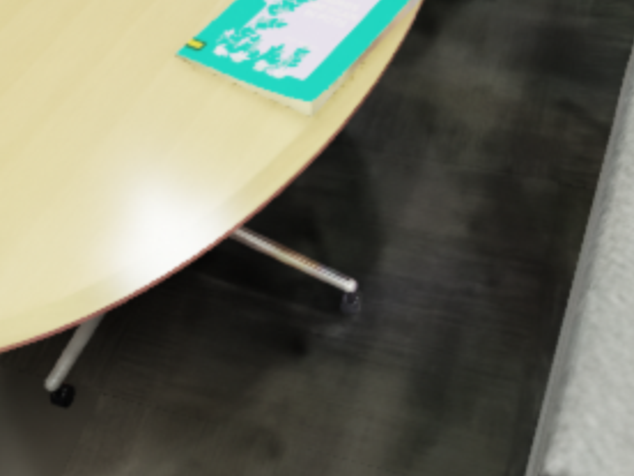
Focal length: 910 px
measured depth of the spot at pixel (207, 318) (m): 1.48
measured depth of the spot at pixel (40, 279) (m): 0.86
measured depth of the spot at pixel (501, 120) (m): 1.75
